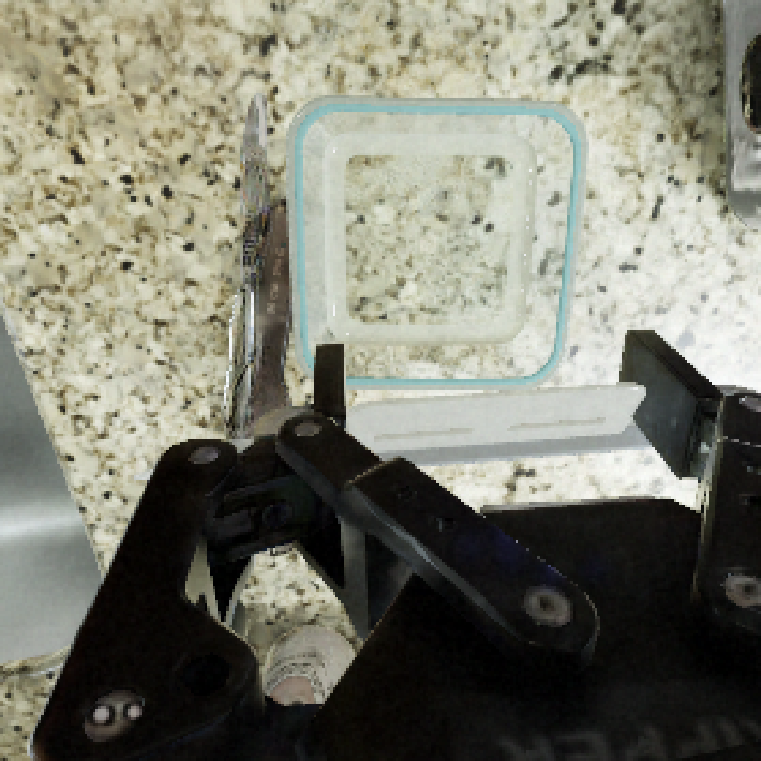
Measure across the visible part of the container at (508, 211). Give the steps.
Physical span ≈ 16.3 cm
Opposite edges: (437, 98), (437, 389)
Apparent span = 389 - 98 = 291 px
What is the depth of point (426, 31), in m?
0.36
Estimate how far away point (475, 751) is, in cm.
6.4
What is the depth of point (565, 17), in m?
0.36
